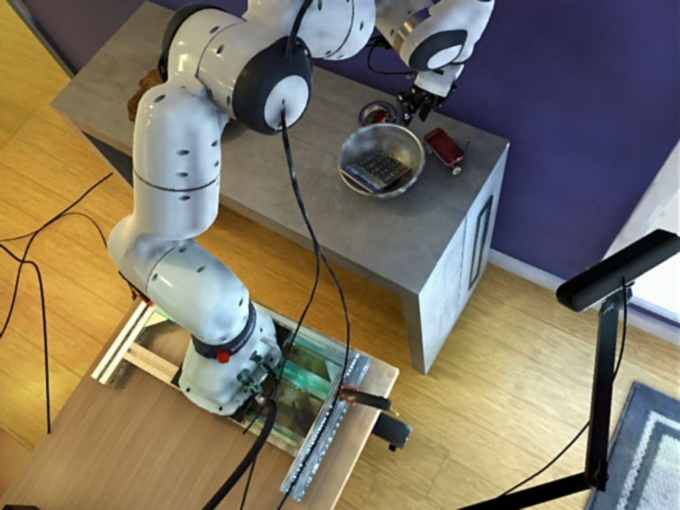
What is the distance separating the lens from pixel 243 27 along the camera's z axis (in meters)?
0.678

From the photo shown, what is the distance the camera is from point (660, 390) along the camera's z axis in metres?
1.772

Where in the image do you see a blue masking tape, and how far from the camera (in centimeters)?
(380,103), 141.5 centimeters

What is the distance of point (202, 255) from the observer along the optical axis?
0.836 meters

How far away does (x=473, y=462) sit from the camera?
1.765 m

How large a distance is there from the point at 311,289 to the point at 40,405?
3.488ft

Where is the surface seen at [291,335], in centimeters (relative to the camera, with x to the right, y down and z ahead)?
(-9.8, 16.4, 116.4)

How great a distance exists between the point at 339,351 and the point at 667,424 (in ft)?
3.917

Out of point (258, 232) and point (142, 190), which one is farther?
point (258, 232)

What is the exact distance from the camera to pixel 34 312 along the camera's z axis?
222.8cm

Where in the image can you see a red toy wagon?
(444, 144)

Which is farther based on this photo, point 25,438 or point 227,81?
point 25,438

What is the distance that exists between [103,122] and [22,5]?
45.05 inches

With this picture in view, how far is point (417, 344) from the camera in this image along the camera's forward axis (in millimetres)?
1607

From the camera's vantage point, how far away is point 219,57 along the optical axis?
660 mm

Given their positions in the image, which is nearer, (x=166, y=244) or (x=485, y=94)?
(x=166, y=244)

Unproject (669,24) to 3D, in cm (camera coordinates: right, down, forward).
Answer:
(54.4, -38.0, 94.1)

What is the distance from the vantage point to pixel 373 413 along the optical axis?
1.112 m

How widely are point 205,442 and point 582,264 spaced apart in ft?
4.017
